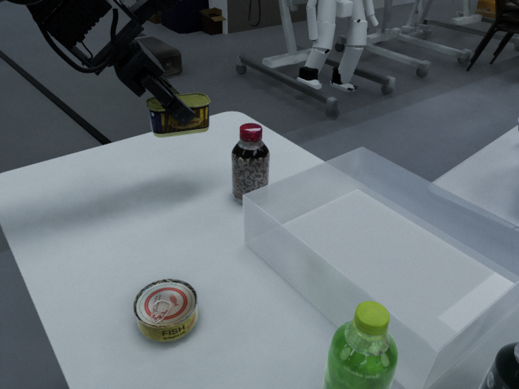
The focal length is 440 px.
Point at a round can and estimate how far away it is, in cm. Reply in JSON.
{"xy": [173, 320], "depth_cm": 52.9}
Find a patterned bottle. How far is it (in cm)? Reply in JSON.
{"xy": [251, 171], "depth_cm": 73.4}
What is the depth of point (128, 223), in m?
0.728
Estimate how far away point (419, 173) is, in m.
2.395
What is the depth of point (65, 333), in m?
0.544
